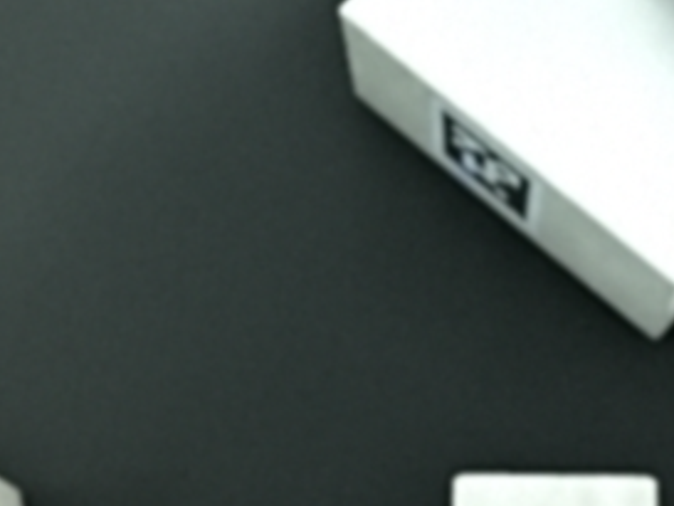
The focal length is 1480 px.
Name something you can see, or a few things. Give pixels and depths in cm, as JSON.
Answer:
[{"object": "white pegged block", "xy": [536, 30], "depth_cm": 23.9}]

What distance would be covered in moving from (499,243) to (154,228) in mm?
62

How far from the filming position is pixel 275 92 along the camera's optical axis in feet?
0.905

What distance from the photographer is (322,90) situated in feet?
0.903

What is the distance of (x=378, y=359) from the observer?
0.842 ft

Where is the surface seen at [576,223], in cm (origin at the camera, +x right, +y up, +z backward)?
(3.9, 0.5, -23.6)

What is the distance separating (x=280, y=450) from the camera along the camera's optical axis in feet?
0.830

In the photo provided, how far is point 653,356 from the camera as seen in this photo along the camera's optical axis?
25.2cm

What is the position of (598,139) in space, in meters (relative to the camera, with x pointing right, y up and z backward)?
(0.041, 0.018, -0.232)

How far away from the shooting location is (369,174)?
269mm

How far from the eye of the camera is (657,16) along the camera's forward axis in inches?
9.39

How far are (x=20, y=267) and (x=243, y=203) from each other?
0.040m

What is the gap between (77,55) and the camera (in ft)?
0.926

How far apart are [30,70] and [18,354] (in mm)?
54

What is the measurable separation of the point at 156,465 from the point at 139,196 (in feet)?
0.162

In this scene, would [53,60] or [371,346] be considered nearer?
[371,346]
